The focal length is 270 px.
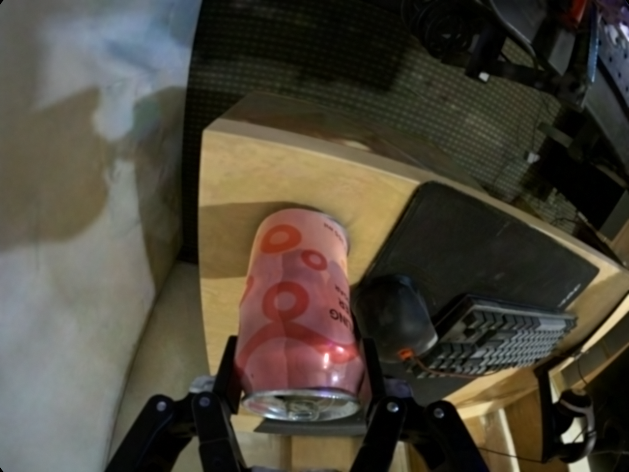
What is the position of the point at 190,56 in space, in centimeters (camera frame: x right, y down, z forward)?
(-40.6, -58.8, 67.8)

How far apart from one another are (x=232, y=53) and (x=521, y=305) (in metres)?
0.952

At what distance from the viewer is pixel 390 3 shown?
54.7 centimetres

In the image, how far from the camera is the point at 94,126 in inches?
14.25

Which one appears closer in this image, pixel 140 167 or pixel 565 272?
pixel 565 272

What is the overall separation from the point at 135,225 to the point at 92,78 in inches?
17.63

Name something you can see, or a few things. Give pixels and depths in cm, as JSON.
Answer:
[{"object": "pink soda can", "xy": [326, 375], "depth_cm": 9.3}, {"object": "black desk mat", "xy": [441, 242], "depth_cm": 19.7}, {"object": "black mouse", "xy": [376, 314], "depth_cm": 20.9}]

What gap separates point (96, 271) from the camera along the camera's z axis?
473 millimetres

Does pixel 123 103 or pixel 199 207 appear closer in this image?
pixel 199 207

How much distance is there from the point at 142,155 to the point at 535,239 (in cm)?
82.2

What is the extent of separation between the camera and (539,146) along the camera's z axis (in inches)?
34.33

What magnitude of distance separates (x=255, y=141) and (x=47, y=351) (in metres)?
0.548

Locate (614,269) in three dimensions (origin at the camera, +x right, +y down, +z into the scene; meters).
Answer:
(0.529, 0.059, 0.258)

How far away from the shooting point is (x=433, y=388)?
444mm

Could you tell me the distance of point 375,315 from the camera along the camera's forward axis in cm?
20.9

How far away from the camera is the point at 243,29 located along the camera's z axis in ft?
2.116

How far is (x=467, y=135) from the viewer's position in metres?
0.876

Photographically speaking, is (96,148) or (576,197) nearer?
(96,148)
